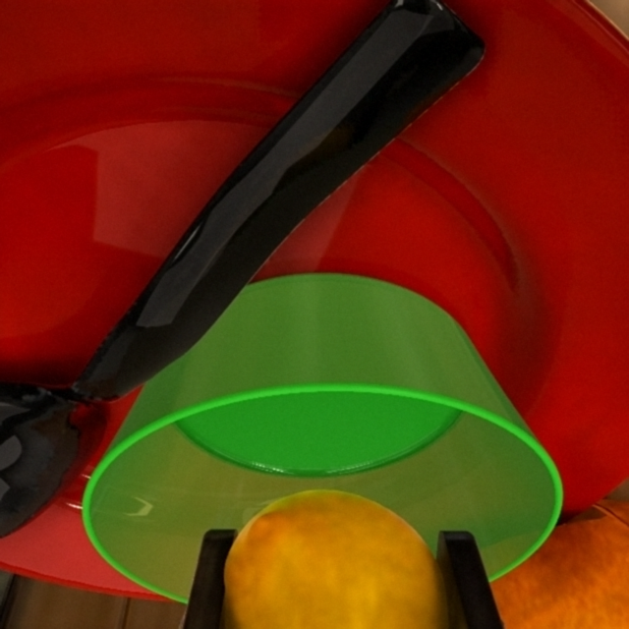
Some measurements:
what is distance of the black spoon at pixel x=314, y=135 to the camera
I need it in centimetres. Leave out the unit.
11.6
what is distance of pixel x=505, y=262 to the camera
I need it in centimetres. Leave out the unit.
16.2
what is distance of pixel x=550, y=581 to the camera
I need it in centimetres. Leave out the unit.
20.2
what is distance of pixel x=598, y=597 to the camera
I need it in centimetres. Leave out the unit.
19.6
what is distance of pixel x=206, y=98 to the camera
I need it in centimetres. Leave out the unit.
13.1
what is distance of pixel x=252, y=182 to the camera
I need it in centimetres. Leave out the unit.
12.4
